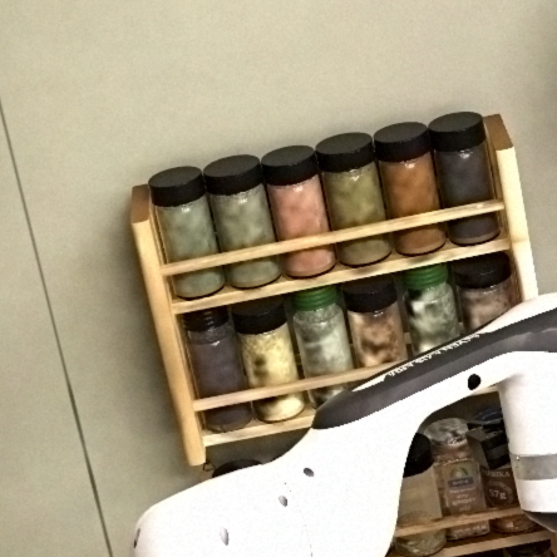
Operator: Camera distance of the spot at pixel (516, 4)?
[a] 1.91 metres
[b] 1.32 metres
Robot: a
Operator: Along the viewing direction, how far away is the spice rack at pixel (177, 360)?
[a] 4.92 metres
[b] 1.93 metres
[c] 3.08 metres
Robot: b
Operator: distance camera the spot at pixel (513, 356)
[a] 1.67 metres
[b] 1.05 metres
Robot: a
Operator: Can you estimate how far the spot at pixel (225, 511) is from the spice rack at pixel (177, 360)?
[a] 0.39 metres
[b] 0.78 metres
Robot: a
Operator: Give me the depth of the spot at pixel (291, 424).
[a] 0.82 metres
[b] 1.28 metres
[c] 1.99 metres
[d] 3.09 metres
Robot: c
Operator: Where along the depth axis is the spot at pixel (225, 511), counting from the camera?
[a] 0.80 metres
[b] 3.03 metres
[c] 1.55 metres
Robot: c
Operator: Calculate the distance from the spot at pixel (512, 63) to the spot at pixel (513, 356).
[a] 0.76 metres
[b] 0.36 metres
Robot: b
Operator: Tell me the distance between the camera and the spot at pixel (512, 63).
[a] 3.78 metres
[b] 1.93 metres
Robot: b
